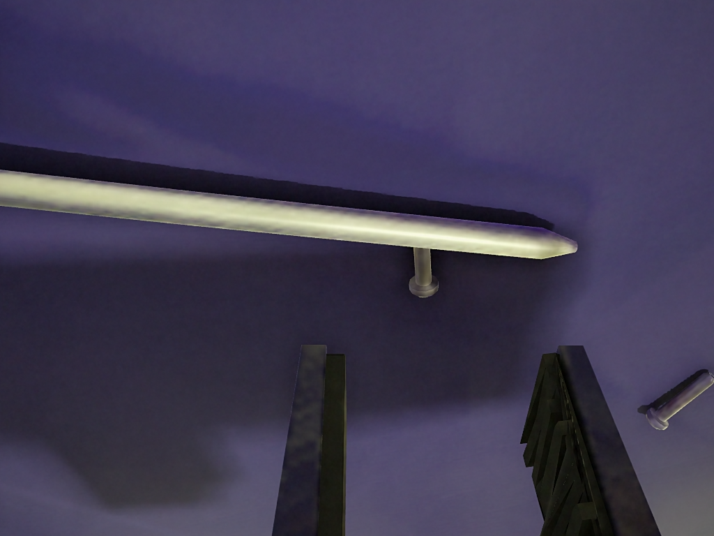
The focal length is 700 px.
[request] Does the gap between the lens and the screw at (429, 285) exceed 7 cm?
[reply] yes
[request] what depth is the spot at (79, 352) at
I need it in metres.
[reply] Looking through the camera, the spot at (79, 352) is about 0.131 m away.
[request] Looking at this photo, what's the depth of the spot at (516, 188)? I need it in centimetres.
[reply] From where the picture was taken, the spot at (516, 188) is about 11.2 cm away.
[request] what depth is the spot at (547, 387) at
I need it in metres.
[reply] The spot at (547, 387) is at a depth of 0.106 m.
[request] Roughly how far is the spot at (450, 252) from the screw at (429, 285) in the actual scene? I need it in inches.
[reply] The actual distance between the spot at (450, 252) and the screw at (429, 285) is close to 0.3 in.
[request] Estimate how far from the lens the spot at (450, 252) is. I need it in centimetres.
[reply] The spot at (450, 252) has a depth from the camera of 12.0 cm.
